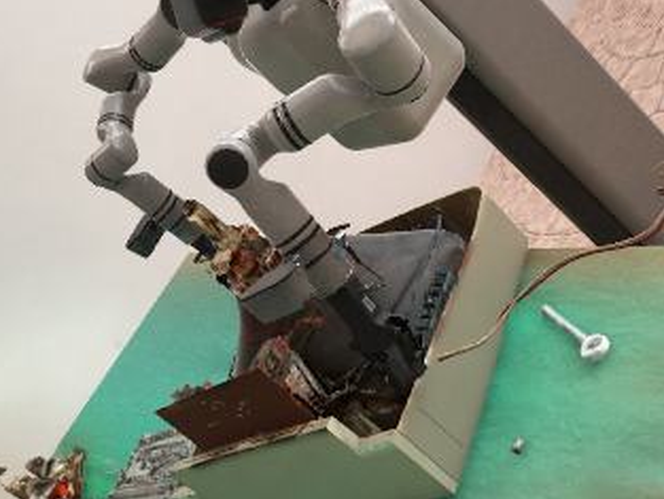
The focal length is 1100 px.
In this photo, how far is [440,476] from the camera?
1.301 meters

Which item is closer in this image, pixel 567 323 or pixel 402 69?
pixel 402 69

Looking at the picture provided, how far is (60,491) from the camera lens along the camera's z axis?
2254 millimetres

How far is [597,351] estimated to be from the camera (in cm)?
126.3

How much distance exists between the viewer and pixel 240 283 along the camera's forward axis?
1.494 metres

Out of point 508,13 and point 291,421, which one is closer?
point 291,421

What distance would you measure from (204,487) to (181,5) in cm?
66.6

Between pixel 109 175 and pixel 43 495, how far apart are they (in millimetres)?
825

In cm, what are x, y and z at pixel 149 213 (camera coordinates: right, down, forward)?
(-30.1, -5.9, 182.2)

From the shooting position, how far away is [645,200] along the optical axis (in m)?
1.783

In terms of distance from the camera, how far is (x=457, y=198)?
1.565 meters

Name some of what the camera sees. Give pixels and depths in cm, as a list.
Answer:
- brown circuit board (272, 379): 136.3 cm
- dark bracket (440, 291): 141.0 cm
- white wrench (588, 345): 127.9 cm

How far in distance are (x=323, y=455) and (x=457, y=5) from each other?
69.3 cm

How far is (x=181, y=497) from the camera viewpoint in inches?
62.16

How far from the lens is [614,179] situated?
175.1 cm

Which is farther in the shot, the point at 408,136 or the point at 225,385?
the point at 408,136

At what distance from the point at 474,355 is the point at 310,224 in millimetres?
302

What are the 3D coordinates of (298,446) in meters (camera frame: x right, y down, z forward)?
(-0.042, 0.245, 1.353)
